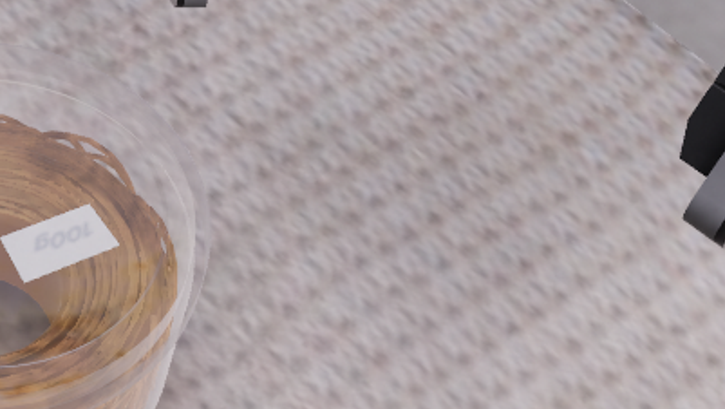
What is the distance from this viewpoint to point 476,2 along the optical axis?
0.573 metres

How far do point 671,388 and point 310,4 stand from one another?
0.459 ft

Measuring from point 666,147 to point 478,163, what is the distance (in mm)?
52

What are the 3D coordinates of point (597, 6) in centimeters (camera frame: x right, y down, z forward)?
(6.4, -5.4, 58.1)

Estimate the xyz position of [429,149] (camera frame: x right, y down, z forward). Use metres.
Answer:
(0.017, -0.014, 0.541)

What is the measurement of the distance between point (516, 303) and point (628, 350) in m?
0.029

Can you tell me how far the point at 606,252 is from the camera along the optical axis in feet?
1.745

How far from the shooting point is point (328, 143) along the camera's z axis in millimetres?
536

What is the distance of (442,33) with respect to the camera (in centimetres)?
56.5

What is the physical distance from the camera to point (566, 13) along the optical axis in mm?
577

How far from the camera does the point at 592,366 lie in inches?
20.12

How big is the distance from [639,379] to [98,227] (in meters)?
0.150

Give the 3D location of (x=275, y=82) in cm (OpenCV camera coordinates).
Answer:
(-2.2, -3.1, 54.4)

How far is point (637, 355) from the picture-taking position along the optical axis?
51.5 cm

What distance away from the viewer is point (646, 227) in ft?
1.768

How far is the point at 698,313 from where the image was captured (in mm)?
526
